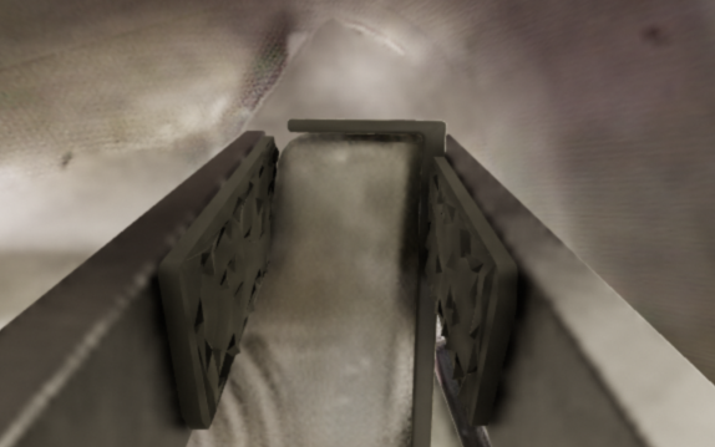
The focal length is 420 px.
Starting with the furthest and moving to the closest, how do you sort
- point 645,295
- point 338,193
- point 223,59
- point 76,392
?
point 223,59 > point 645,295 > point 338,193 > point 76,392

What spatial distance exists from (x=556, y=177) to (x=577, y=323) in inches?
5.56

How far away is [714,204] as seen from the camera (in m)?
0.11

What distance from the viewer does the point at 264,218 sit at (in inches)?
2.99

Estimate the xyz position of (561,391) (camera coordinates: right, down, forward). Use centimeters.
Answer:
(1.6, 1.3, 3.2)

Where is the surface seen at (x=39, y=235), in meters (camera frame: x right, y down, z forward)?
(-0.121, 0.004, 0.163)

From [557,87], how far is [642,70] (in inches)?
1.12

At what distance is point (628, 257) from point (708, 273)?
24mm

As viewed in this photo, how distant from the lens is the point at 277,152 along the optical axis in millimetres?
85

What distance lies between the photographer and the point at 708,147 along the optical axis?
0.357 ft

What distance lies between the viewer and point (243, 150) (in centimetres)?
7.3

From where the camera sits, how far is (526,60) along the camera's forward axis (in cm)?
14.6

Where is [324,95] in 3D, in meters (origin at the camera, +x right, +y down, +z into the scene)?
(-0.015, -0.059, 0.189)

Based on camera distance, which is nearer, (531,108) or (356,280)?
(356,280)

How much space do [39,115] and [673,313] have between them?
0.755ft

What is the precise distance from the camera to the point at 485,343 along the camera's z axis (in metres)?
0.04

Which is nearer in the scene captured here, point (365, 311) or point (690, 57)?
point (365, 311)

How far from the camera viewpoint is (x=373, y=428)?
8.8 centimetres

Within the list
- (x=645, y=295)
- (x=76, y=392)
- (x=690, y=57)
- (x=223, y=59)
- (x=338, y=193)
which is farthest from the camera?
(x=223, y=59)

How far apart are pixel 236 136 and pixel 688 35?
15.7 centimetres

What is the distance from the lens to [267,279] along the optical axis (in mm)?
83

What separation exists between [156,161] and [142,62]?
1.51 inches

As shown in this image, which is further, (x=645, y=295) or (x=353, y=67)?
(x=353, y=67)
